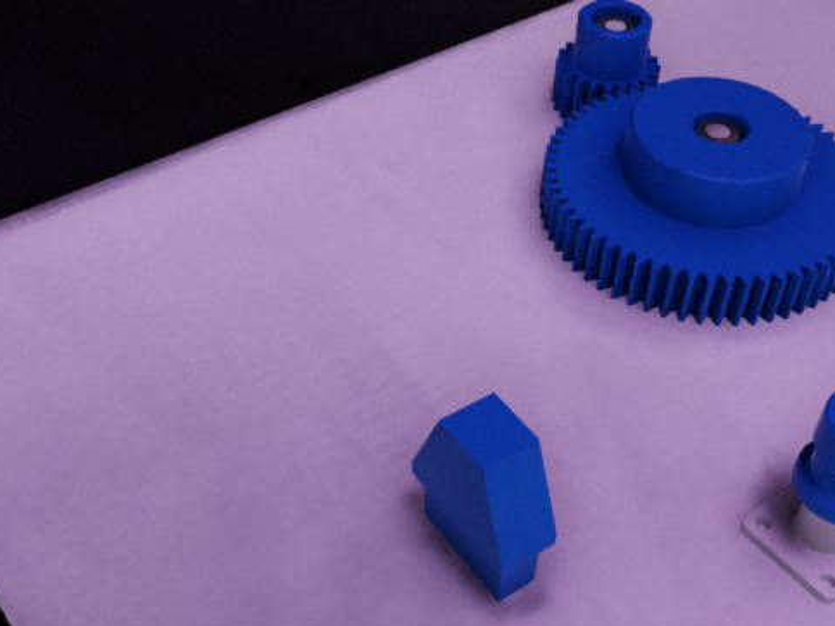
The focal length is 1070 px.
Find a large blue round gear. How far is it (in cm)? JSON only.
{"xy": [711, 238], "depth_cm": 19.0}
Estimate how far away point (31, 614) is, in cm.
14.8
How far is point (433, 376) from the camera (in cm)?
18.0
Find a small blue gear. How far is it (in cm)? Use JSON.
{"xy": [585, 57], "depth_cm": 22.1}
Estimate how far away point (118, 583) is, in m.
0.15
